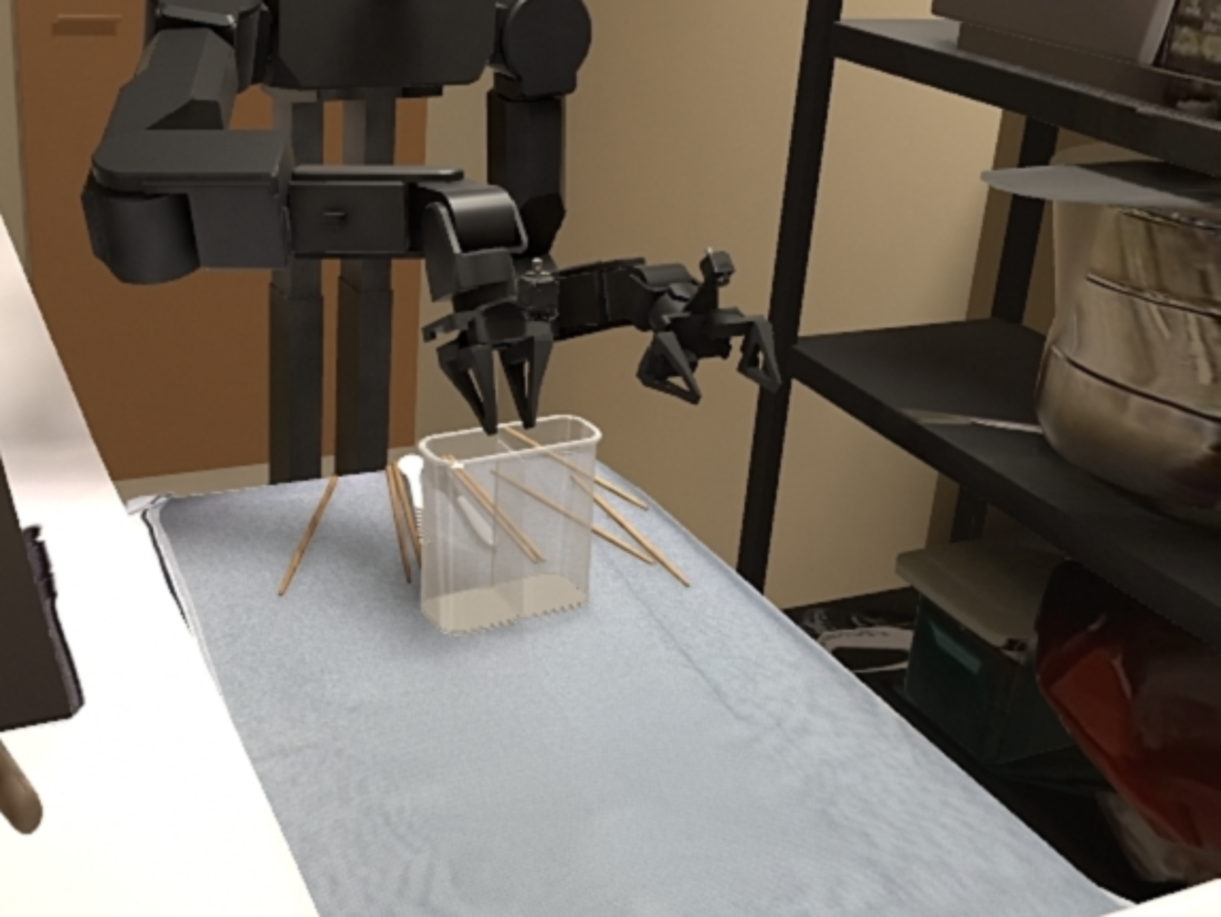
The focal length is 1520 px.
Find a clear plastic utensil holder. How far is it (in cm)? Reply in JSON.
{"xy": [479, 567], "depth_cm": 126.8}
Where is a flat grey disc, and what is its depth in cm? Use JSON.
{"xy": [1158, 190], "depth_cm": 132.9}
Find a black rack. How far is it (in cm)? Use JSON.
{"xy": [958, 373], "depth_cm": 181.2}
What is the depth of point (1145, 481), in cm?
145.8
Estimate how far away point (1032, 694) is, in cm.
171.2
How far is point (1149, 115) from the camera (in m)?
1.320
